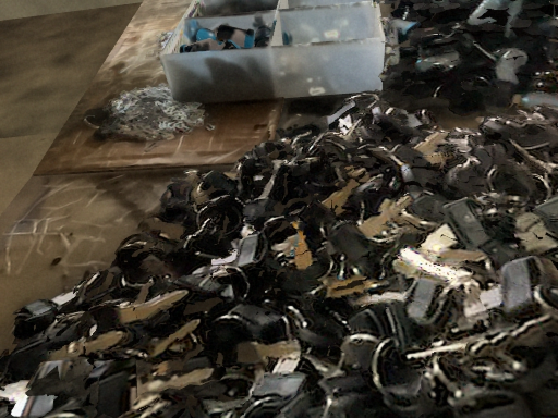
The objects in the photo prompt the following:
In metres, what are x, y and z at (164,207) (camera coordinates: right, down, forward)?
(-0.071, -0.001, 0.327)

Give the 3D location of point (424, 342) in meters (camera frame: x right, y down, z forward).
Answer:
(0.057, 0.052, 0.207)

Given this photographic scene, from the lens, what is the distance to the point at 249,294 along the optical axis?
0.259 m

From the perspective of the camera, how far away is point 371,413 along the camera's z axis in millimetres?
190

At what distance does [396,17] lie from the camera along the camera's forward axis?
1.450ft

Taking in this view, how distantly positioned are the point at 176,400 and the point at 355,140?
18.7cm

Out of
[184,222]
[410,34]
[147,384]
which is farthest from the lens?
[410,34]

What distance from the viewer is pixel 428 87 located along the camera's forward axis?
395 mm

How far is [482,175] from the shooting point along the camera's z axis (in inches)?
10.62

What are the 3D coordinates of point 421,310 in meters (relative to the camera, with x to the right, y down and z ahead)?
(0.057, 0.041, 0.211)

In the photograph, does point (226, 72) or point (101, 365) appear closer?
point (101, 365)

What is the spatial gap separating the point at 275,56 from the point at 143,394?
0.948ft

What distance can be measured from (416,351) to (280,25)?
349mm

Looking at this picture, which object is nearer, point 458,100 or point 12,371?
point 12,371

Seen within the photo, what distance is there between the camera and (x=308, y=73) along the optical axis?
41.5 cm

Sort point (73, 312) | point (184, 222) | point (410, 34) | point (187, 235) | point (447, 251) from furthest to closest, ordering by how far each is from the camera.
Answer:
point (410, 34) → point (184, 222) → point (187, 235) → point (73, 312) → point (447, 251)

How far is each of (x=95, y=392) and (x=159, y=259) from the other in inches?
3.83

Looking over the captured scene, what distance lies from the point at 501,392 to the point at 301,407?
6.8 centimetres

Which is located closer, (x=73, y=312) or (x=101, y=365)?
(x=101, y=365)

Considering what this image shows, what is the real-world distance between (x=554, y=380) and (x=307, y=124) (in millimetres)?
250

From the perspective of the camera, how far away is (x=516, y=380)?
0.556 feet

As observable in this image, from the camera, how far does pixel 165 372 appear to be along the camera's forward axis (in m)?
0.227

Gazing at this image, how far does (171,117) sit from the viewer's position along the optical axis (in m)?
0.410
